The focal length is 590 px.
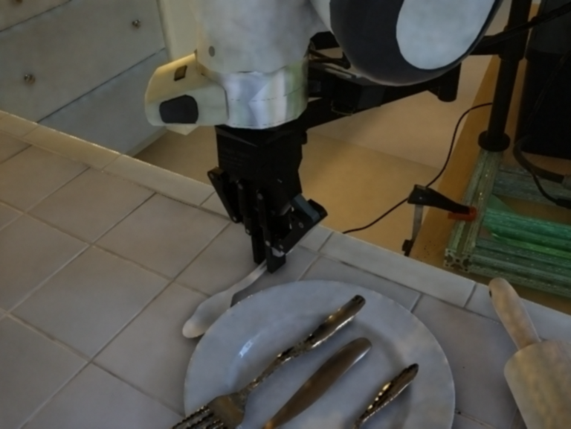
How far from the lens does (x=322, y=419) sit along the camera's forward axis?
457 mm

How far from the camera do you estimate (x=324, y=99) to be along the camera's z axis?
2.325 ft

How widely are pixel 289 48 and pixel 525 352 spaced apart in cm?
28.6

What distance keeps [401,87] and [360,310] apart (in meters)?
0.330

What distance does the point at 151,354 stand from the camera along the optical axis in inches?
20.60

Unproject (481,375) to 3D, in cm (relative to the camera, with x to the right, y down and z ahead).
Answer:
(16.3, 13.4, 49.1)

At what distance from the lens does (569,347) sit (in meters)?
0.442

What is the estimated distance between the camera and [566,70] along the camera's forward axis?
952 millimetres

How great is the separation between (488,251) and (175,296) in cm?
47.8

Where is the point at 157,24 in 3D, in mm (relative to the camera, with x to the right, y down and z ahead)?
(-473, -705, 2196)

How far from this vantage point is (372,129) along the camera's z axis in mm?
2498

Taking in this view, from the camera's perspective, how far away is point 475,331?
527 millimetres

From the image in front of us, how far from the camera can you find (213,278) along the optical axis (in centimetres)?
59.2

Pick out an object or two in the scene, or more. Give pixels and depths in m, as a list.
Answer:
- white plastic spoon (215, 303): 0.554 m
- metal fork (343, 356): 0.492 m
- metal spoon (397, 386): 0.466 m

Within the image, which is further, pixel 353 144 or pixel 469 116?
pixel 353 144

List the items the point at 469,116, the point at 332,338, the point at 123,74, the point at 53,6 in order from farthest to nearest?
the point at 123,74 → the point at 53,6 → the point at 469,116 → the point at 332,338

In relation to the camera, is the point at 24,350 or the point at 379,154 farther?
the point at 379,154

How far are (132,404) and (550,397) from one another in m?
0.320
